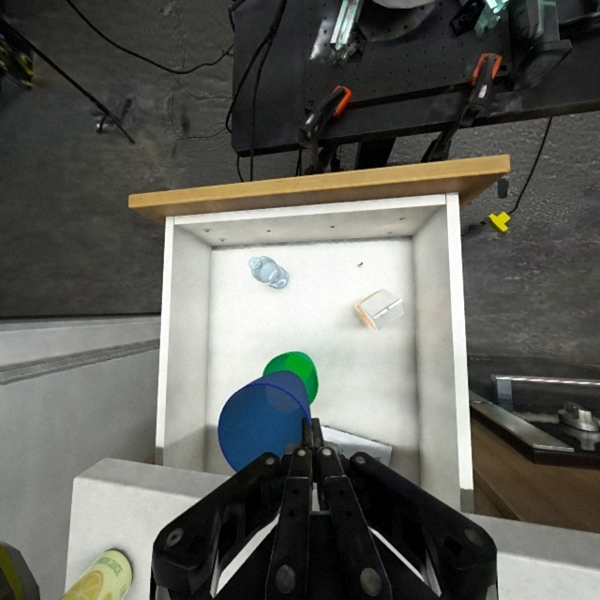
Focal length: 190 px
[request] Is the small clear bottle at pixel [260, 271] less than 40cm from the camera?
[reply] Yes
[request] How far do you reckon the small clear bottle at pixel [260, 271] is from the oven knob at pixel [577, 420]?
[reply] About 53cm
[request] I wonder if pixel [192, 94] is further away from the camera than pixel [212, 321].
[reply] Yes
